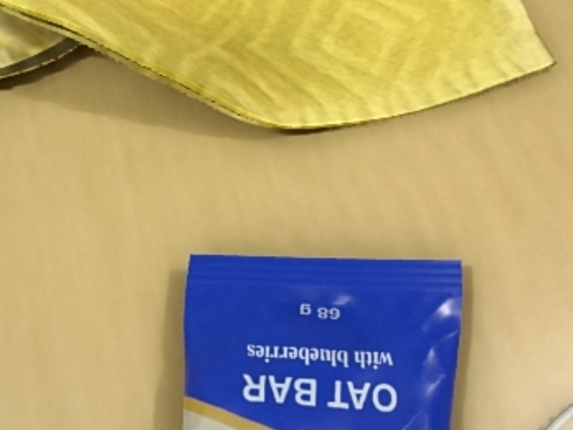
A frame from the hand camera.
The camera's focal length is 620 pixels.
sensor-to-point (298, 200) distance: 187 millimetres
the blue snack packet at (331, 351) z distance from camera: 151 millimetres
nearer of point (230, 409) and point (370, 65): point (230, 409)
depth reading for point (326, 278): 162 millimetres
